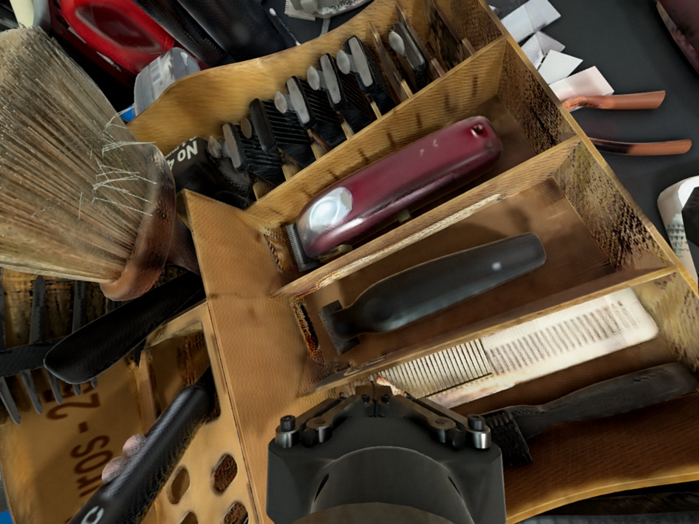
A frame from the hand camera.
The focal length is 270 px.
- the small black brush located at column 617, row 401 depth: 15.4 cm.
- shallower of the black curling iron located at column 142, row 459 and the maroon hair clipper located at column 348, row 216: The black curling iron.
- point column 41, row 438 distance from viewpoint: 13.6 cm.
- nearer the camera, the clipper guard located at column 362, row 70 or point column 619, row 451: Point column 619, row 451.
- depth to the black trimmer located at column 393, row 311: 18.3 cm.
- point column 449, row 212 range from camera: 17.8 cm.
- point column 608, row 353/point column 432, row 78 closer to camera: Point column 608, row 353.
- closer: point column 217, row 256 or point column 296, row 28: Point column 217, row 256.
